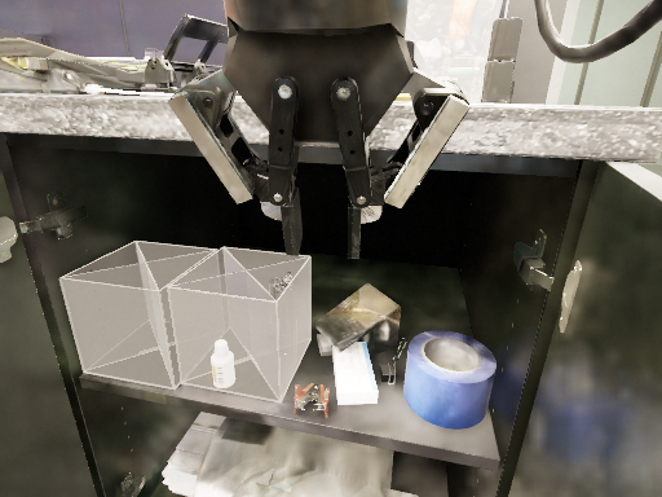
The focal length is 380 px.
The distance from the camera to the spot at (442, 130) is seven inches.
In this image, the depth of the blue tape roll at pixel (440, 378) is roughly eighteen inches.
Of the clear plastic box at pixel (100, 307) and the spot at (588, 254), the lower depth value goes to the spot at (588, 254).
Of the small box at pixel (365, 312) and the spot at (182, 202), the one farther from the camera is the spot at (182, 202).
